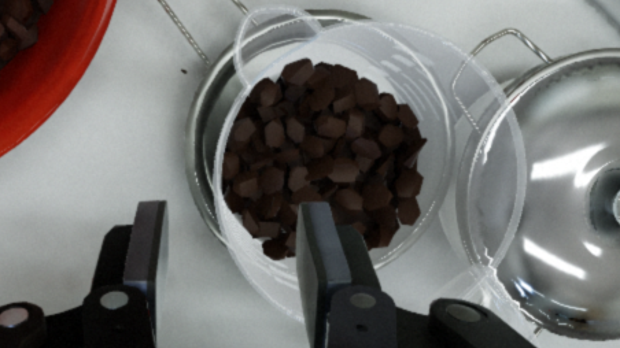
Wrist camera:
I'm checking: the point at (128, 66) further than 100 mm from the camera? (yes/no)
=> yes
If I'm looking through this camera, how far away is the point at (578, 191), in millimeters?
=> 242 mm
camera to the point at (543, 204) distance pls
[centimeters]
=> 24.1 cm
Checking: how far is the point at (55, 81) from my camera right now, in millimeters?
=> 204 mm
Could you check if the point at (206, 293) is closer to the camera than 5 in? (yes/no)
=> no
